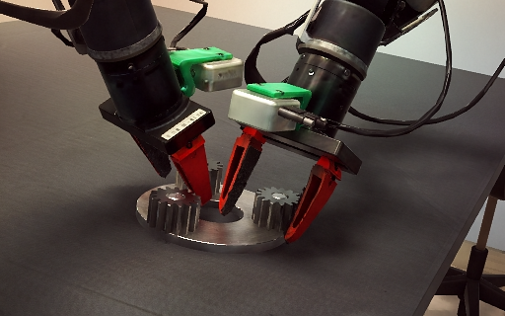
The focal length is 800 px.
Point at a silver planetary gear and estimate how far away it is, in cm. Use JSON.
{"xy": [171, 214], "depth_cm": 63.8}
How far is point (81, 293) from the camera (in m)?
0.548
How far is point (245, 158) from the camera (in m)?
0.683
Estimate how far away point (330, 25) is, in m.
0.664
